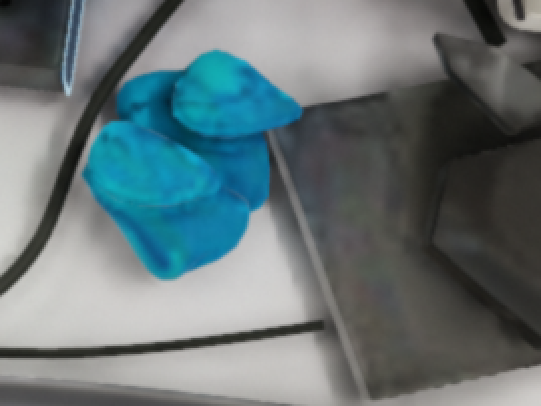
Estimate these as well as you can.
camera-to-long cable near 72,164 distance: 0.303 metres
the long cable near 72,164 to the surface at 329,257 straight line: 0.097 metres
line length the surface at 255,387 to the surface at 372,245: 0.066 metres
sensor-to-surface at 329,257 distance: 0.307 metres
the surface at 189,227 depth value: 0.283 metres
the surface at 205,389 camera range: 0.306 metres
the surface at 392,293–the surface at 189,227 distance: 0.076 metres
